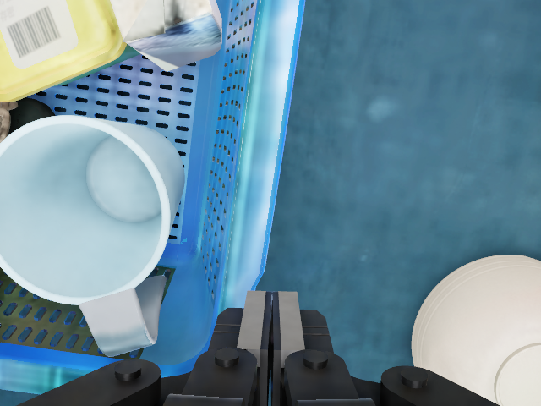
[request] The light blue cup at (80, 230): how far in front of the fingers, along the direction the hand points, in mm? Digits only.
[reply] 155
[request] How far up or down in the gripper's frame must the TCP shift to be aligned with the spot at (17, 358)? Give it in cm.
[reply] down by 5.8
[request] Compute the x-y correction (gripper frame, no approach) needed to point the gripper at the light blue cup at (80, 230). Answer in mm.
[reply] left by 104, down by 14
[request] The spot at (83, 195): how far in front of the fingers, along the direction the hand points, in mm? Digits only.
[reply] 181
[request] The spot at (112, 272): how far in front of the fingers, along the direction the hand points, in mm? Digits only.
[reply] 115
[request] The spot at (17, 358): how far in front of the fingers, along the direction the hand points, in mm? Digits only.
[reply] 96
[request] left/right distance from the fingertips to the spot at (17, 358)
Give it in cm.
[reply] left by 11.6
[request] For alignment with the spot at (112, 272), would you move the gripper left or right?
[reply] left
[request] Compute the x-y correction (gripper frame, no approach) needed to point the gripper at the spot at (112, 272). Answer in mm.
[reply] left by 76, down by 24
